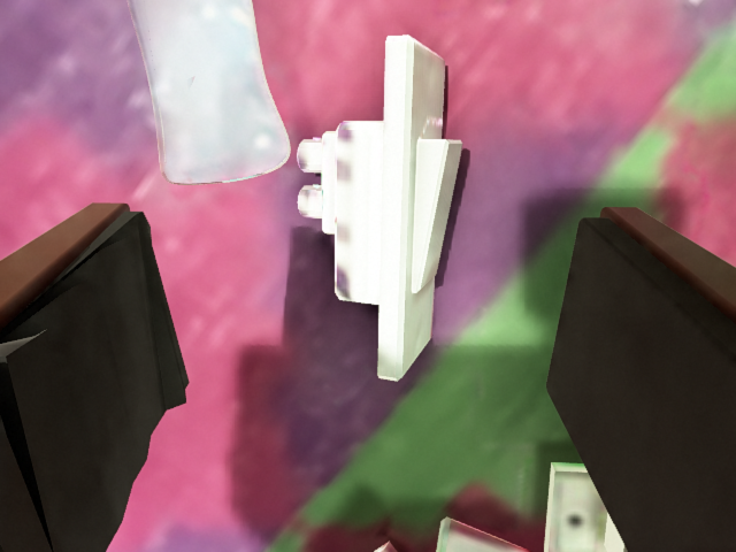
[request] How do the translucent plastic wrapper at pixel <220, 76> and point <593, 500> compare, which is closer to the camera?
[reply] the translucent plastic wrapper at pixel <220, 76>
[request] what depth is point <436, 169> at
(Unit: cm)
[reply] around 8.8 cm
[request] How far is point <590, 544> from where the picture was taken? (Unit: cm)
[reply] around 12.0 cm
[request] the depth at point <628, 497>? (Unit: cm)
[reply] around 5.2 cm
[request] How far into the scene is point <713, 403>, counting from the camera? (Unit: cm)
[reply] around 4.0 cm
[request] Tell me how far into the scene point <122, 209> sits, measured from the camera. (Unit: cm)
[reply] around 6.1 cm
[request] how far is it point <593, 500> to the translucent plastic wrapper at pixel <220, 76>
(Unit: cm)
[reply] around 11.5 cm
